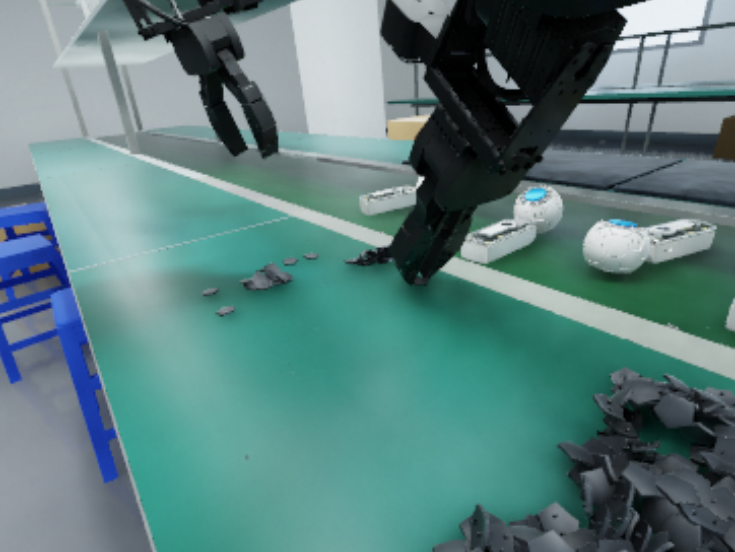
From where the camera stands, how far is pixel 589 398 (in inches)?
10.94

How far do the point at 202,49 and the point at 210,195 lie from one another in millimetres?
484

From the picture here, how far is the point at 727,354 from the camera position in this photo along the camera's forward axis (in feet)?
1.005

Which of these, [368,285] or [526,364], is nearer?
[526,364]

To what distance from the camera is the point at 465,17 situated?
0.968 feet

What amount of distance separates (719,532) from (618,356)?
164mm

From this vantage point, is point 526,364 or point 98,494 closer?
point 526,364

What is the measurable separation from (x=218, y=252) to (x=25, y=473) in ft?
3.812

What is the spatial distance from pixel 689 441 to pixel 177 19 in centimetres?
66.8

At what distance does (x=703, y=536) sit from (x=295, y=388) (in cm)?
25.1

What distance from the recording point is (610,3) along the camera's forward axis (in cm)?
22.2

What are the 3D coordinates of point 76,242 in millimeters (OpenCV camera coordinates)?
(-489, -50, 759)

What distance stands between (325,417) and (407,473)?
75mm

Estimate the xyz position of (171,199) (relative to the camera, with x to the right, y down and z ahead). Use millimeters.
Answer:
(-441, -163, 1023)

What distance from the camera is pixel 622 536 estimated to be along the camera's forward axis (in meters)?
0.177

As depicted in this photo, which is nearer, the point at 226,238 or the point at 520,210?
the point at 520,210

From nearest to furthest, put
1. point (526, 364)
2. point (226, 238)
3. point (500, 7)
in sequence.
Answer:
point (500, 7), point (526, 364), point (226, 238)

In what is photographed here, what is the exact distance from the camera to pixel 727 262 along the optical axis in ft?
1.569

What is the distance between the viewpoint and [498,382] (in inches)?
11.95

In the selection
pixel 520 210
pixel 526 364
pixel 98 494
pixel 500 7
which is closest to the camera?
pixel 500 7

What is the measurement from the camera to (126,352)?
397 mm

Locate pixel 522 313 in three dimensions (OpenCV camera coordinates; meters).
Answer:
(0.144, 0.037, 0.393)

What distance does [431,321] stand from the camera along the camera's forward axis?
395mm
